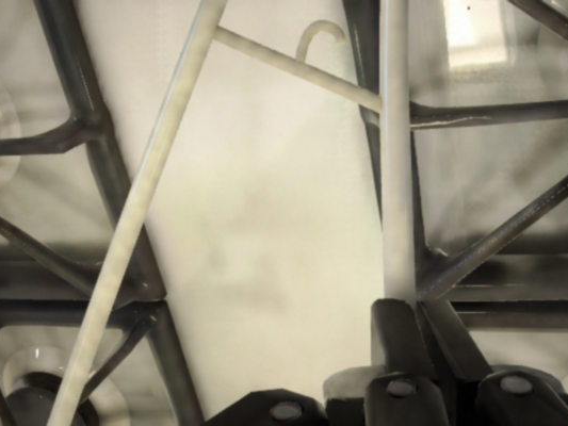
The surface at 394,208 sits 16.4cm from the camera.
The surface at 394,208 lies at a distance from the surface at 320,383 of about 32.5cm.
Relative to the camera, the white hanger near 393,269 sits at a depth of 16.3cm.
The z-distance from the camera to the stove grate near 109,173 is 42.8cm.
The surface at 45,240 is more remote from the camera than the surface at 224,105 by 11.6cm.
The distance of the white hanger near 393,269 from the stove grate near 109,173 is about 29.1cm.
The depth of the surface at 338,69 is 37.0cm.
